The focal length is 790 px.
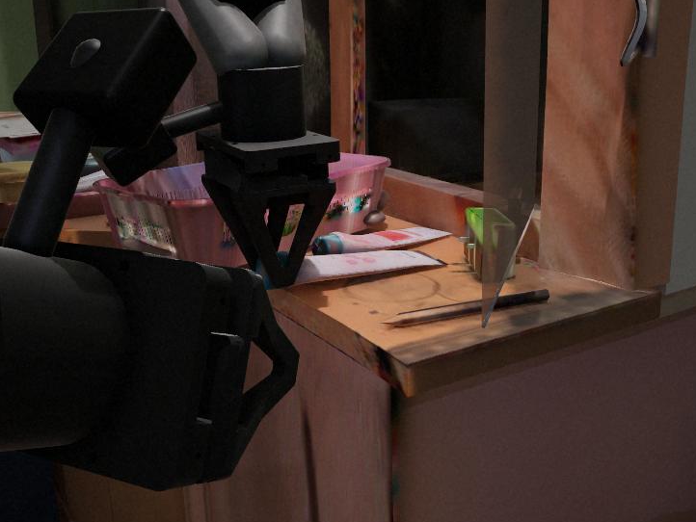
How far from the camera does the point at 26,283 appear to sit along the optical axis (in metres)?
0.206

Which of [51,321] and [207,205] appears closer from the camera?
[51,321]

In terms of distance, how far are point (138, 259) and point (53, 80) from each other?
6.0 cm

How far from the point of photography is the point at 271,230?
0.570m

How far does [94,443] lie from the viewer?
23.3cm

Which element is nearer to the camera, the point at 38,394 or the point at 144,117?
the point at 38,394

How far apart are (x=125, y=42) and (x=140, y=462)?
0.123 m

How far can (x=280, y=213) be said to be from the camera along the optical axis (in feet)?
1.872

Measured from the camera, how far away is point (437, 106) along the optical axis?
3.209 feet

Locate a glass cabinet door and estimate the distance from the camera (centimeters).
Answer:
[519, 132], 50.3 centimeters

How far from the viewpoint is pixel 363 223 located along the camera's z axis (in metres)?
0.713

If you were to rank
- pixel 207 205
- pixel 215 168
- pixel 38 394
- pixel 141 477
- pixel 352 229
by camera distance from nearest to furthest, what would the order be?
1. pixel 38 394
2. pixel 141 477
3. pixel 215 168
4. pixel 207 205
5. pixel 352 229

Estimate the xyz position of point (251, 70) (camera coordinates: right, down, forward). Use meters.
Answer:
(-0.060, -0.117, 0.489)

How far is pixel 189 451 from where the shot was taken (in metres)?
0.224

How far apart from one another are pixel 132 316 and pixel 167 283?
0.015m

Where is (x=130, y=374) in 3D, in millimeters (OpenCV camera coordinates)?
(-63, 33, 231)

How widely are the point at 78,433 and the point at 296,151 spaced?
0.287 meters

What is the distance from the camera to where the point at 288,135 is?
0.507m
